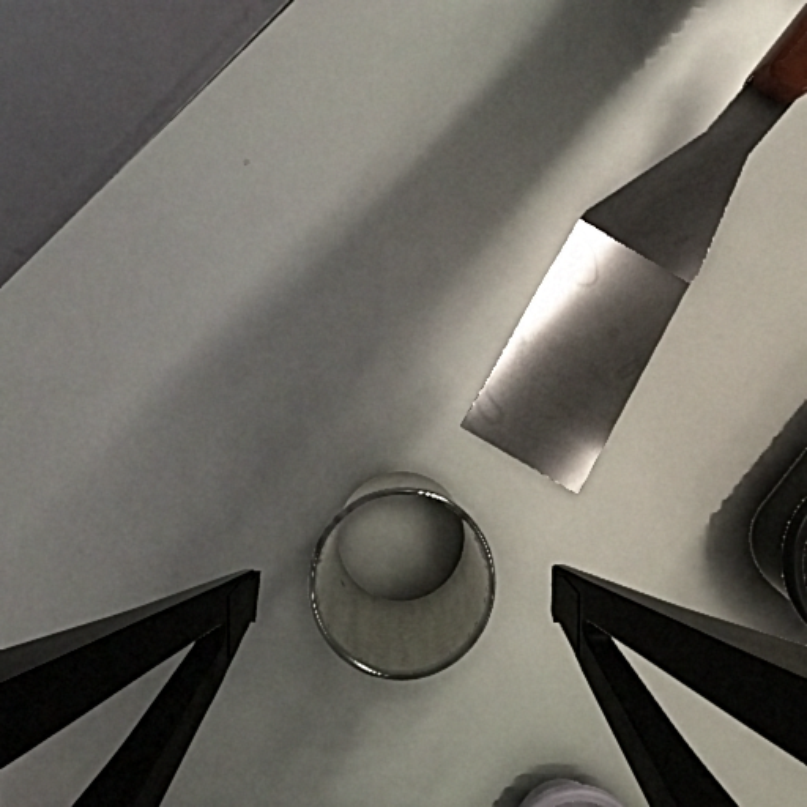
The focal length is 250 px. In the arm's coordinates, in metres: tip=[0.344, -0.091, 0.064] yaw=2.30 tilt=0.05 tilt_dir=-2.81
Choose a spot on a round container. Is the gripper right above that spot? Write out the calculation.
Round container: pixel (364, 631)
Where the gripper would land: (401, 523)
Error right in the image: about -0.016 m
Error up in the image: about -0.036 m
Image right, in the arm's axes = (cos(yaw), sin(yaw)) = (cos(2.30), sin(2.30)) = (-0.666, 0.746)
Image up, in the arm's axes = (-sin(yaw), cos(yaw)) = (-0.746, -0.666)
Move = error right * image right + error up * image up = -0.016 * (-0.666, 0.746) + (-0.036) * (-0.746, -0.666) = (0.038, 0.012) m
New position = tip + move = (0.344, -0.091) + (0.038, 0.012) = (0.382, -0.079) m
Length of the move = sqrt(0.038^2 + 0.012^2) = 0.040 m
Lined up (within 0.02 m)? 0.040 >= 0.02, so no
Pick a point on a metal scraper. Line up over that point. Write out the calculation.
Metal scraper: pixel (626, 314)
Where the gripper would land: (401, 523)
Error right in the image: about 0.120 m
Error up in the image: about 0.107 m
Image right, in the arm's axes = (cos(yaw), sin(yaw)) = (cos(2.30), sin(2.30)) = (-0.666, 0.746)
Image up, in the arm's axes = (-sin(yaw), cos(yaw)) = (-0.746, -0.666)
Move = error right * image right + error up * image up = 0.120 * (-0.666, 0.746) + 0.107 * (-0.746, -0.666) = (-0.160, 0.018) m
New position = tip + move = (0.344, -0.091) + (-0.160, 0.018) = (0.184, -0.073) m
Length of the move = sqrt((-0.160)^2 + 0.018^2) = 0.161 m
Lined up before moving (within 0.02 m)? 0.161 >= 0.02, so no
